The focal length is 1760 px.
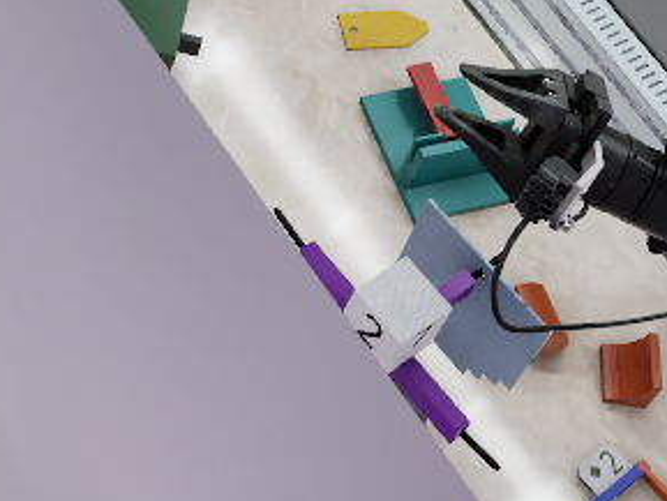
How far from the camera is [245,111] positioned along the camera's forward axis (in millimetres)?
1616

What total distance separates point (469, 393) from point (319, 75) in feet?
1.129

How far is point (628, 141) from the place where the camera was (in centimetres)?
126.3

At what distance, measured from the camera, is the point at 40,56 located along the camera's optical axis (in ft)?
2.165

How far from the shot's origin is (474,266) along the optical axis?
137.8 centimetres

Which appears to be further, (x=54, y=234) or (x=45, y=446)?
(x=45, y=446)

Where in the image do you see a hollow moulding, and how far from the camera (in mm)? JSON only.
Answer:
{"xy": [628, 363], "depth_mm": 1555}

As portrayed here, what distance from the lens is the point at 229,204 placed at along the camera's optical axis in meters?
0.576

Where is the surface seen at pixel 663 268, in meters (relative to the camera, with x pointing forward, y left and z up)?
(1.638, -0.303, -0.017)

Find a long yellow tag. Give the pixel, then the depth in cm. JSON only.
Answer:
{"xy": [377, 31], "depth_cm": 169.5}

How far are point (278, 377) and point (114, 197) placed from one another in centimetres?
10.6

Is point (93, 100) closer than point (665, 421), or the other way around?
point (93, 100)

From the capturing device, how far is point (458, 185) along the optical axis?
1617 mm

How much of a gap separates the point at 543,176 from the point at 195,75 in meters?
0.539

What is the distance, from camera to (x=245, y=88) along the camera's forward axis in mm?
1629

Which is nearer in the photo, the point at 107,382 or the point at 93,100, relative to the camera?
the point at 93,100

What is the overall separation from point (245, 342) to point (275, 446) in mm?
42

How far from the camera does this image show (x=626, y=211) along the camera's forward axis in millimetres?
1269

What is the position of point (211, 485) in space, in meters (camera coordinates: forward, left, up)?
(0.698, 0.049, -0.094)
